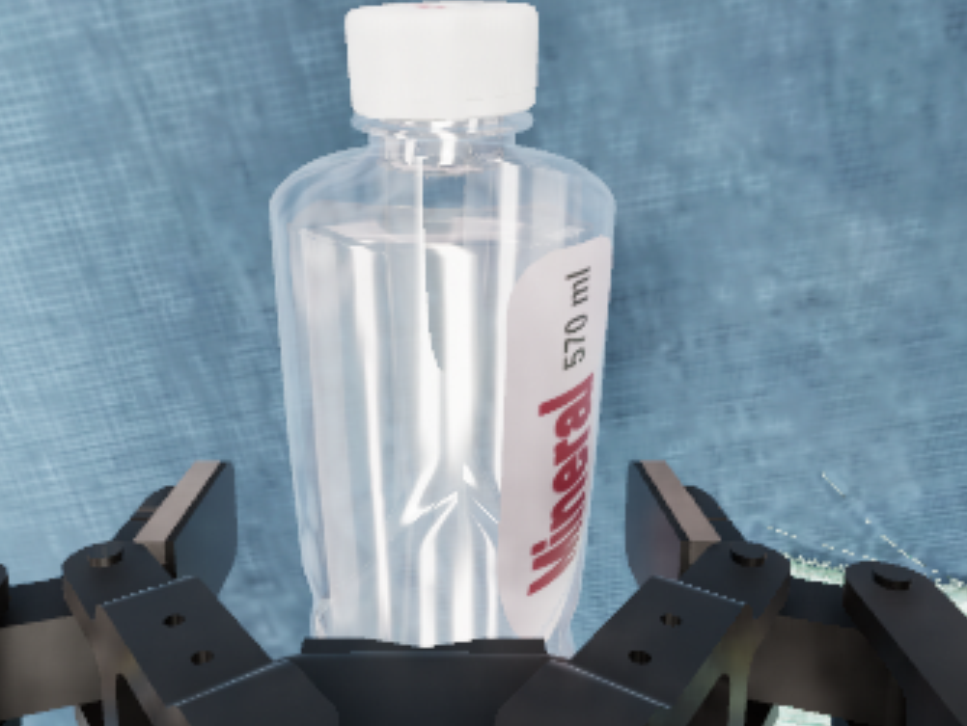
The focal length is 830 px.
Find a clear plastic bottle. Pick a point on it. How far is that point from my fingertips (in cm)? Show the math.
Where the fingertips would meet: pixel (431, 498), depth ≈ 17.2 cm
Clear plastic bottle: pixel (502, 319), depth ≈ 12.8 cm
Forward = object depth − fingertip depth = 12.8 − 17.2 = -4.4 cm
Right of the fingertips ≈ 1.2 cm
Down from the fingertips ≈ -3.9 cm
Distance = √(forward² + right² + down²) = √((-4.4)² + 1.2² + (-3.9)²) = 6.0 cm
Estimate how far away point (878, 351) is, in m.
0.20
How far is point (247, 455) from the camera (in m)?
0.21
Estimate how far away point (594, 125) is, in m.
0.18
